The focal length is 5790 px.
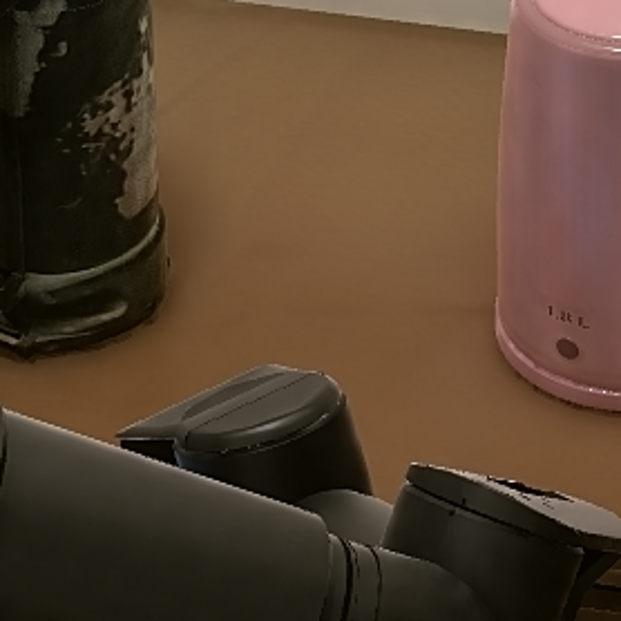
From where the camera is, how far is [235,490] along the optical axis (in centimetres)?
219.9

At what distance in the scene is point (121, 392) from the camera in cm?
299.8

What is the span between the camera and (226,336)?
3.033 meters

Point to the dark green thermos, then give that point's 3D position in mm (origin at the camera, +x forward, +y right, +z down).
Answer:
[83,101], at (2932, -115, -106)

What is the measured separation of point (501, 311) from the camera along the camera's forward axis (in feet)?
9.861

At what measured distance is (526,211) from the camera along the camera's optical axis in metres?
2.932

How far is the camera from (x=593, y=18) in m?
2.861

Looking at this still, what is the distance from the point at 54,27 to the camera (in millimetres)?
2900

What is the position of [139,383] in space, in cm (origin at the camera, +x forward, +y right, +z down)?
(300.4, -8.9, 3.8)

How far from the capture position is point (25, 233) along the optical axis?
2.983 meters

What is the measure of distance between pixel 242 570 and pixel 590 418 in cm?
82.5

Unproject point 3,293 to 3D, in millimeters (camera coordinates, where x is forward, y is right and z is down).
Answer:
(2986, -159, -9)

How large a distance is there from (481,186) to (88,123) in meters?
0.282

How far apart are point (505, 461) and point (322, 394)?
0.466 meters
